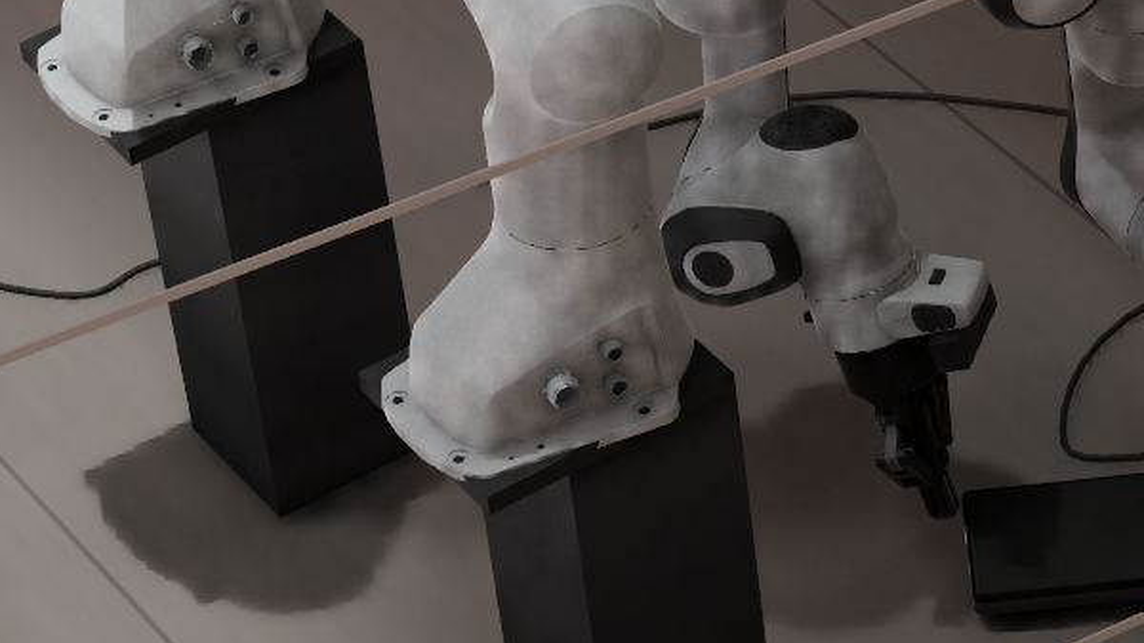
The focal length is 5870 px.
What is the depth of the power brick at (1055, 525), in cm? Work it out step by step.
Real size ≈ 9.4 cm
Edges: (1051, 482), (1064, 606)
Size in the image = √((1064 - 1051)² + (606 - 482)²) = 125 px
Distance from the camera = focal length · real size / size in the image = 5870 · 9.4 / 125 = 441.4 cm
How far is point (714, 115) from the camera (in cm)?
443.0
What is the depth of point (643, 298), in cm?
401.7
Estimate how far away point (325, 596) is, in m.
4.60
